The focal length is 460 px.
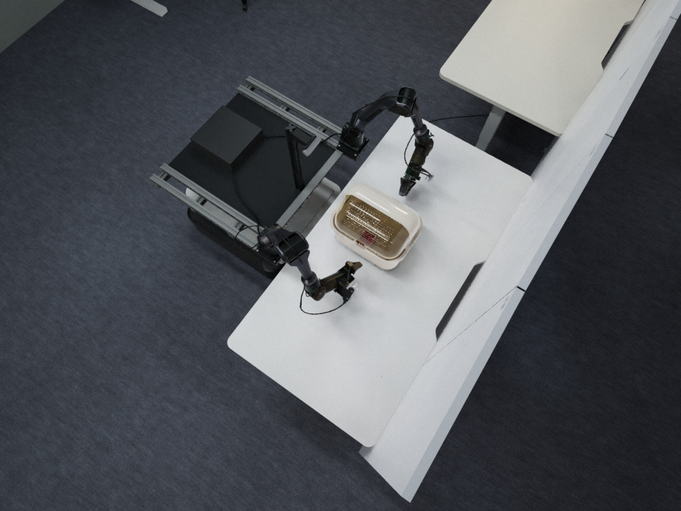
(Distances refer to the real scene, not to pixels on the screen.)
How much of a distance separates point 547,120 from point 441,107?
3.499ft

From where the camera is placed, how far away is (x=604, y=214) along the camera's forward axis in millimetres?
2882

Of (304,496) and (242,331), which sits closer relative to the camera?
(242,331)

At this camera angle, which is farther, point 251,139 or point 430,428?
point 251,139

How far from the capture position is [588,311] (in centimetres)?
265.0

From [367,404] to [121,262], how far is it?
1827 millimetres

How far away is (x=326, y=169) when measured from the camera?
2.06 metres

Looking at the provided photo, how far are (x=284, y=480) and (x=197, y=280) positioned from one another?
1.21 m

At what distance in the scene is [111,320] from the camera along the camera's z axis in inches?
103.52

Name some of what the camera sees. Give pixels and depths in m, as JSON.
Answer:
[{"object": "box", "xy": [387, 224], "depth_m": 1.750}]

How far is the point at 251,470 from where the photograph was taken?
2342mm

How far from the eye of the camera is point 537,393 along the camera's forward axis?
2.48 metres

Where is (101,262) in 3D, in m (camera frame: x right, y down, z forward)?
(-1.437, 0.043, 2.760)

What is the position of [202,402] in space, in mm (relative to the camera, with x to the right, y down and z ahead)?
(-742, 791, 2464)

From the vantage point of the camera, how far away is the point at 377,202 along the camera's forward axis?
177.3cm

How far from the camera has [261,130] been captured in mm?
2086

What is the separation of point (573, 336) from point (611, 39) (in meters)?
1.61

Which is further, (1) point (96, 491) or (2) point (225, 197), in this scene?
(1) point (96, 491)
